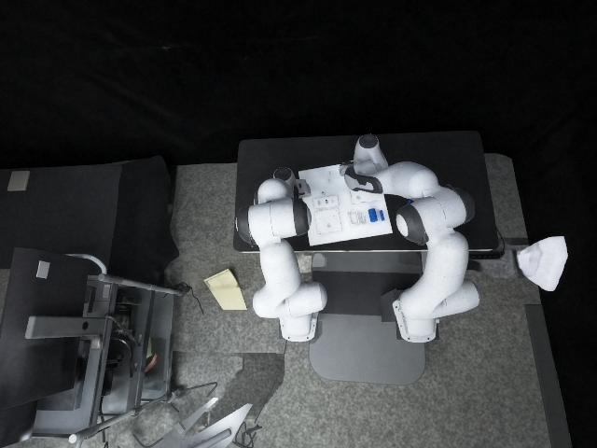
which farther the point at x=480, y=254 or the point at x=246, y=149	the point at x=480, y=254
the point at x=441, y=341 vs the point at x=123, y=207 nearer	the point at x=123, y=207
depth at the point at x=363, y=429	1.99 meters
